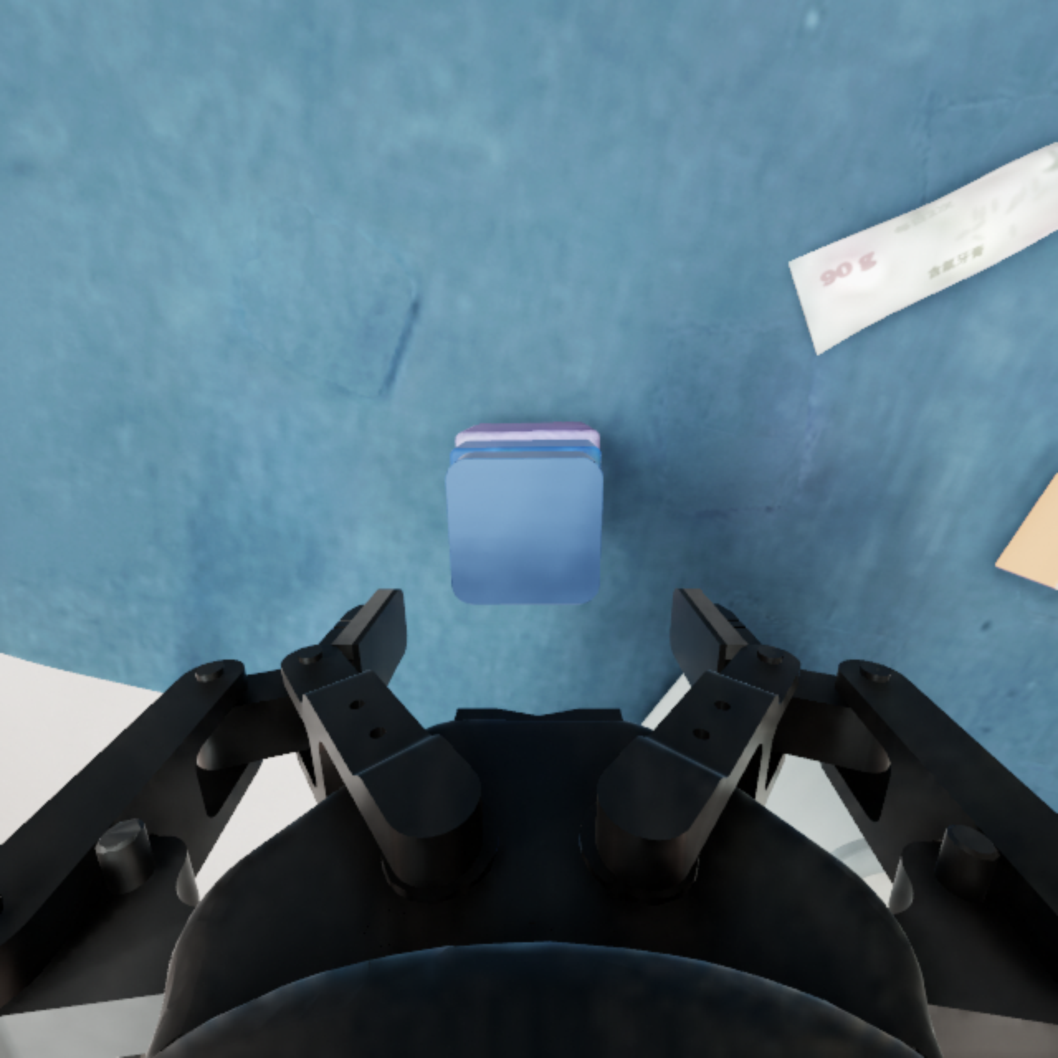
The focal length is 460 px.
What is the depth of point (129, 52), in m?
0.238
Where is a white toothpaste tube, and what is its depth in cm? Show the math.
Position in the image: (891, 281)
Edges: (919, 208), (953, 284)
Size in pixels = √((953 - 919)² + (284 - 208)²) = 83 px
True size ≈ 4.5 cm
Distance = focal length · true size / size in pixels = 460 · 4.5 / 83 = 24.9 cm
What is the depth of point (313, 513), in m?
0.306
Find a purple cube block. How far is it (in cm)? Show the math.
Position in the image: (584, 433)
Edges: (461, 432), (599, 435)
Size in pixels = √((599 - 461)² + (435 - 432)²) = 138 px
True size ≈ 6.7 cm
Distance = focal length · true size / size in pixels = 460 · 6.7 / 138 = 22.3 cm
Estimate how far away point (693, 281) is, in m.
0.263
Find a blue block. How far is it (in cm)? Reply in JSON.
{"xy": [529, 552], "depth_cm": 18.1}
